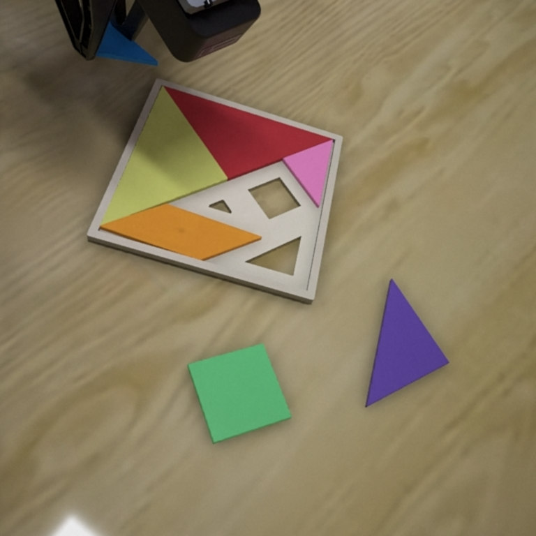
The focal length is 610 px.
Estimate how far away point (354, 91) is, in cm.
43.7
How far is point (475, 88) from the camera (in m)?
0.466
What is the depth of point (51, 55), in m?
0.394
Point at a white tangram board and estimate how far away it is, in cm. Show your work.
Pixel: (228, 268)
Opposite edges: (120, 158), (328, 217)
Size in pixels = √((328 - 120)² + (217 - 158)²) = 216 px
Actual size ≈ 12.6 cm
Distance = focal length · actual size / size in pixels = 610 · 12.6 / 216 = 35.6 cm
